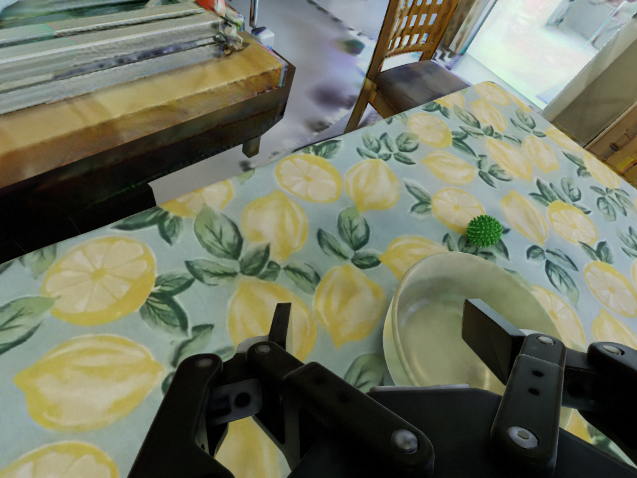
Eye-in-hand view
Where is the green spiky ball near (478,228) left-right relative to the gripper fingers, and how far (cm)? right 15.5 cm
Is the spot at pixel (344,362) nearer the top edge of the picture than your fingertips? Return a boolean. false
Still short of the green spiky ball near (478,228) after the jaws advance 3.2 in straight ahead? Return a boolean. true
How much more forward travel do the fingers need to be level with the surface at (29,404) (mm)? about 22 mm
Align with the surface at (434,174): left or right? right
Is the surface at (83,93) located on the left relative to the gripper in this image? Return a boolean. true
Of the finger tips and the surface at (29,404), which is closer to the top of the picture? the finger tips
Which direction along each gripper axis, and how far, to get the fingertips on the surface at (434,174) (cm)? right 13.6 cm, then up 6.1 cm, then forward 27.7 cm
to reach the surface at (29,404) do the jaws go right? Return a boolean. false
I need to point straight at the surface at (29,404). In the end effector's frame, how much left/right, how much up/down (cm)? left 21.2 cm, then down 7.4 cm
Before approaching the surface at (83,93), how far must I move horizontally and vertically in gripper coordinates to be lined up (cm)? left 22.4 cm, then up 13.3 cm
